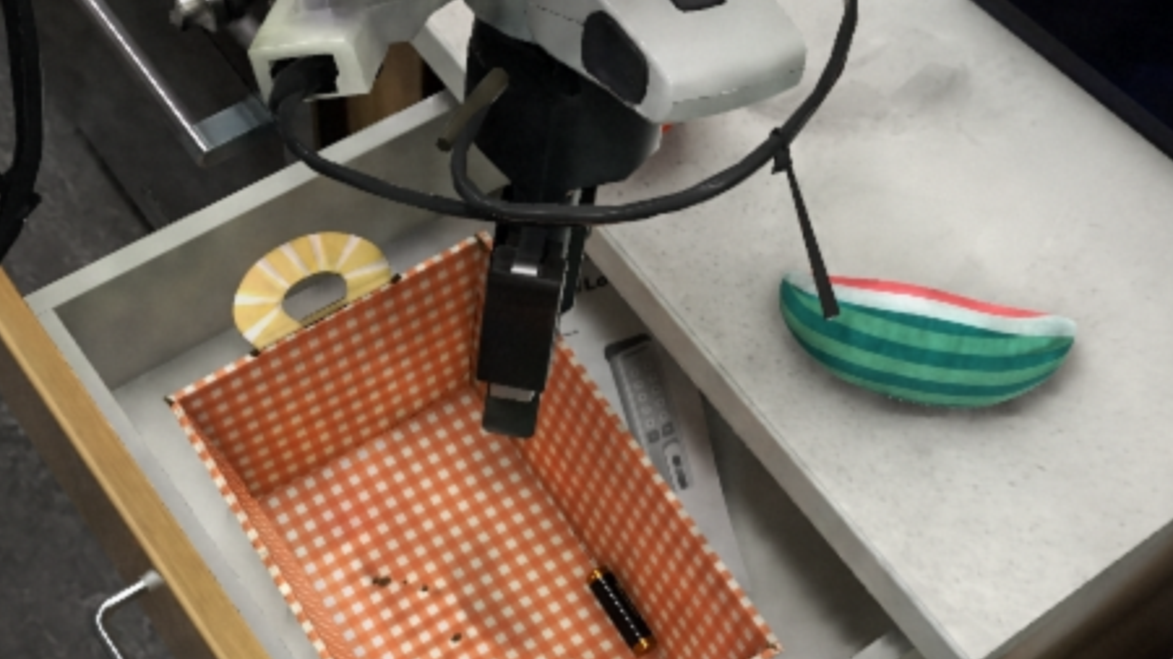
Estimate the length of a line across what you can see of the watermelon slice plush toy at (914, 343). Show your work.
True size ~ 12.5 cm
Edges: (782, 315), (1052, 373)
Apparent size = sqrt((1052 - 782)**2 + (373 - 315)**2) = 276 px
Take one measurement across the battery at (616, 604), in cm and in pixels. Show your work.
True size ~ 5.1 cm
Edges: (594, 570), (648, 652)
Apparent size = sqrt((648 - 594)**2 + (652 - 570)**2) = 98 px
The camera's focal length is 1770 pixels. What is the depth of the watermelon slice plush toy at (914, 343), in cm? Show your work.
Distance = focal length * true size / apparent size = 1770 * 12.5 / 276 = 80.2 cm
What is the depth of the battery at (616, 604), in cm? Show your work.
Distance = focal length * true size / apparent size = 1770 * 5.1 / 98 = 92.1 cm
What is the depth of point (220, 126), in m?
1.194
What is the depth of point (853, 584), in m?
0.938
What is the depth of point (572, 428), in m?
0.881
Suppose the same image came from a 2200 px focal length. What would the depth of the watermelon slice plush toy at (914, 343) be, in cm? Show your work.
Distance = focal length * true size / apparent size = 2200 * 12.5 / 276 = 99.6 cm
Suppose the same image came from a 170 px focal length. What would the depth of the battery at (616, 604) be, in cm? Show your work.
Distance = focal length * true size / apparent size = 170 * 5.1 / 98 = 8.8 cm
